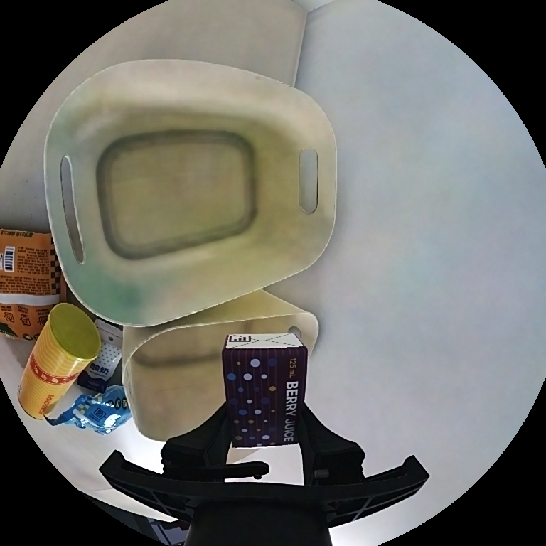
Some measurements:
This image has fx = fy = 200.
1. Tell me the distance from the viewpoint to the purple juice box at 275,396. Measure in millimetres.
109 millimetres, roughly.
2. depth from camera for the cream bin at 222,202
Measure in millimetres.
Looks like 264 millimetres.
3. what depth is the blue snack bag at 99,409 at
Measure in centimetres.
It's 15 centimetres away.
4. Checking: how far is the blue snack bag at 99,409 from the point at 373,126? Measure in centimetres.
Roughly 50 centimetres in a straight line.
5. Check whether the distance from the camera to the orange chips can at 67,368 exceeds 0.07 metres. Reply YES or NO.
YES
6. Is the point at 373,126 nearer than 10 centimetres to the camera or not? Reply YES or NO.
NO
